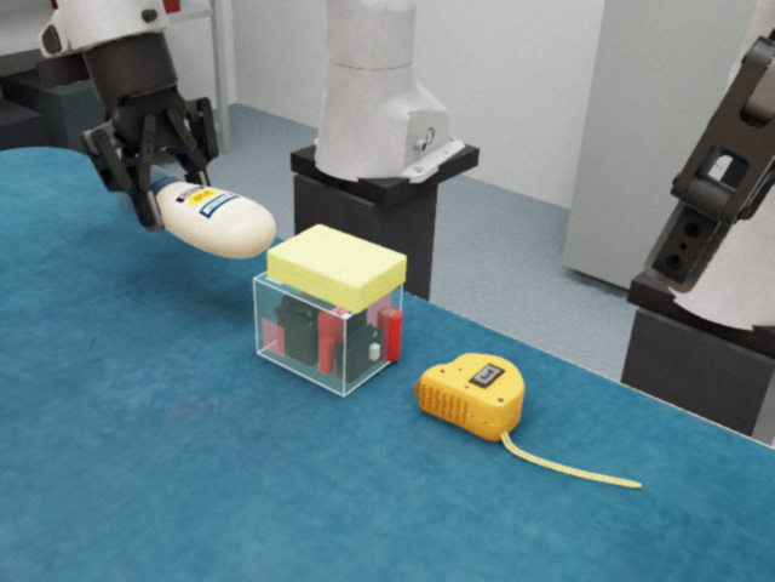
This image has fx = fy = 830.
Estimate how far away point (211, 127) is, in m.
0.814
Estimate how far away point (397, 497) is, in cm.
60.0
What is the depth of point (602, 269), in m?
2.287
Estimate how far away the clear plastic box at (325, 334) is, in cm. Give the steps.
Physical span ≈ 12.9 cm
Opposite edges: (255, 328), (400, 342)
Span in pixels = sqrt((400 - 255)^2 + (342 - 328)^2) = 146 px
Distance = focal length * physical span / span in pixels = 830 * 12.9 / 146 = 73.3 cm
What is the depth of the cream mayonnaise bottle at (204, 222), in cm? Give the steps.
Physical span ≈ 6.0 cm
Opposite edges: (196, 247), (217, 189)
Span in pixels = sqrt((217 - 196)^2 + (247 - 189)^2) = 62 px
Distance = focal length * physical span / span in pixels = 830 * 6.0 / 62 = 80.3 cm
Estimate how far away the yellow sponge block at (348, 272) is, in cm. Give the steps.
Physical span ≈ 10.7 cm
Opposite edges: (275, 246), (393, 289)
Span in pixels = sqrt((393 - 275)^2 + (289 - 246)^2) = 126 px
Distance = focal length * physical span / span in pixels = 830 * 10.7 / 126 = 70.5 cm
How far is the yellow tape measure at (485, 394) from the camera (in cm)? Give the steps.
Physical span ≈ 8.0 cm
Opposite edges: (429, 368), (520, 411)
Span in pixels = sqrt((520 - 429)^2 + (411 - 368)^2) = 101 px
Distance = focal length * physical span / span in pixels = 830 * 8.0 / 101 = 65.7 cm
